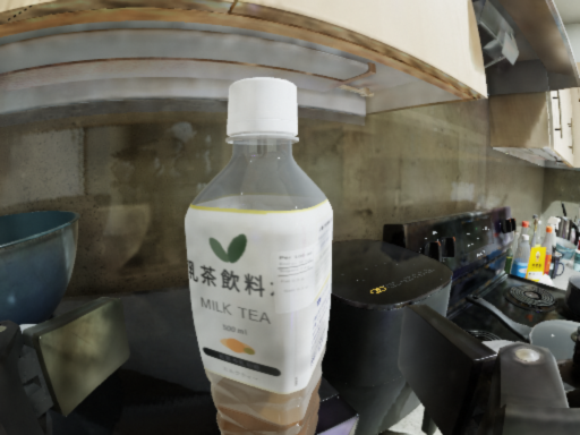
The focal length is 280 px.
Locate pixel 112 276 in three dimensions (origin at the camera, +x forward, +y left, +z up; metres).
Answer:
(0.409, 0.306, -0.103)

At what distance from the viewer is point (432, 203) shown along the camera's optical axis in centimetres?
78.1

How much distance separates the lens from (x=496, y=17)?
502 mm

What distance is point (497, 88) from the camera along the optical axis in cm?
86.9

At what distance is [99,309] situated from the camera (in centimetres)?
6.2

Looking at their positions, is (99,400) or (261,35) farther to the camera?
(261,35)

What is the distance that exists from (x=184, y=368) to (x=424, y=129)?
0.799 m

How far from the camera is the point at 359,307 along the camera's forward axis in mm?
333

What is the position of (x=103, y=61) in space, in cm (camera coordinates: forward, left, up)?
(28.2, 25.5, 21.4)

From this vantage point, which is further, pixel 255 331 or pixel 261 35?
pixel 261 35

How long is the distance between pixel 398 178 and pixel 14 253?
2.476 ft

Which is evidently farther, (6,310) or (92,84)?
(92,84)

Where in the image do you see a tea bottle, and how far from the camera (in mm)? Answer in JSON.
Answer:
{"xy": [254, 230], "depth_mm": 96}

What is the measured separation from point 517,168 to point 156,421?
5.811 feet

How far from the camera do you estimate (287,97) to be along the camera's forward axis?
10.7 centimetres

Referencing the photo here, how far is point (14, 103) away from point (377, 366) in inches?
27.60

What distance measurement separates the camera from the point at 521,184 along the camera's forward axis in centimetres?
126.3

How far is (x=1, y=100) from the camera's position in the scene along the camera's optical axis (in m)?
0.256
